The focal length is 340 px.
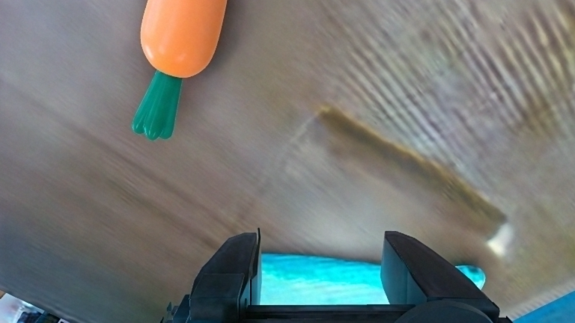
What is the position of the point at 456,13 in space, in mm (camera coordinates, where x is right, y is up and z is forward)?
(75, 66, 150)

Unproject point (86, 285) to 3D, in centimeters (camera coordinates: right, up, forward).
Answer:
(-14.5, -9.0, 24.5)

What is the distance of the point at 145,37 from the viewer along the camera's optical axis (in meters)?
0.13

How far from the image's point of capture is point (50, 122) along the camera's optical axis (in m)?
0.18

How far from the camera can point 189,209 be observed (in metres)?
0.21

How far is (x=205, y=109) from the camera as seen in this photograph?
0.17 m

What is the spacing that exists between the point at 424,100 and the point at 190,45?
0.376 feet

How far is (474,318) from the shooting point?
85mm

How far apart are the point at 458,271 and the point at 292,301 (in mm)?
146

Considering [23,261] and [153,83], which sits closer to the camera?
[153,83]

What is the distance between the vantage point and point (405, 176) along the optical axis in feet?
0.64

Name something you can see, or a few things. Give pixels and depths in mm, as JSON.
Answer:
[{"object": "orange carrot", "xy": [165, 39], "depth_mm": 128}]

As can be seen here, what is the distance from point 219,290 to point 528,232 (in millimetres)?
209

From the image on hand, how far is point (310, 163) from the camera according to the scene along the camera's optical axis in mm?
190

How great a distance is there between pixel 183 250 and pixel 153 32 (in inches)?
5.78

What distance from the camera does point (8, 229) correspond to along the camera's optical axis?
218mm

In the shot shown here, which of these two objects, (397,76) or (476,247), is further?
(476,247)

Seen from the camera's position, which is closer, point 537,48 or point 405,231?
point 537,48
